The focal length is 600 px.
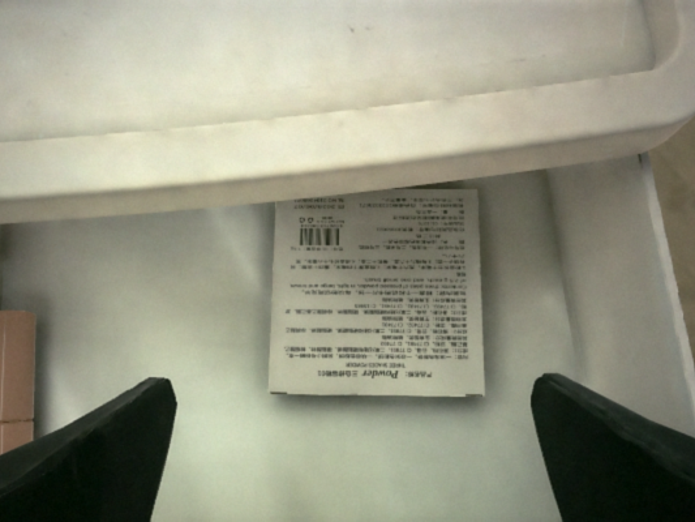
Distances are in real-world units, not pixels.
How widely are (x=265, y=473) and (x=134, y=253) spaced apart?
10.1 cm

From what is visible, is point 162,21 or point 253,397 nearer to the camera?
point 162,21

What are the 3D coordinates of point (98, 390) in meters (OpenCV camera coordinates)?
(-0.096, 0.050, 0.232)

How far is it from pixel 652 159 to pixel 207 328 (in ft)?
1.089

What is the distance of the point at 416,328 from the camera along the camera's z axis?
0.218 m

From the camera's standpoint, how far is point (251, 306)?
0.237 m

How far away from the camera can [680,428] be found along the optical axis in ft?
0.540

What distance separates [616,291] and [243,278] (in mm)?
136

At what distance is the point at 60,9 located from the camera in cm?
17.9

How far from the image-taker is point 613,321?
0.651ft

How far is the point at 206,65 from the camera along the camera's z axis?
173mm

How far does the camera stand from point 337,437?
0.739 feet

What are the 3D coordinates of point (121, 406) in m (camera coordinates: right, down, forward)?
(-0.045, 0.029, 0.119)

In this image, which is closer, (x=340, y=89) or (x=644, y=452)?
(x=644, y=452)

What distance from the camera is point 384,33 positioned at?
0.173 meters

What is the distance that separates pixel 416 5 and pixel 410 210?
0.251ft

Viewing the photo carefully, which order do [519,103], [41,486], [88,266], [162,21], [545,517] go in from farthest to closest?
1. [88,266]
2. [545,517]
3. [162,21]
4. [519,103]
5. [41,486]
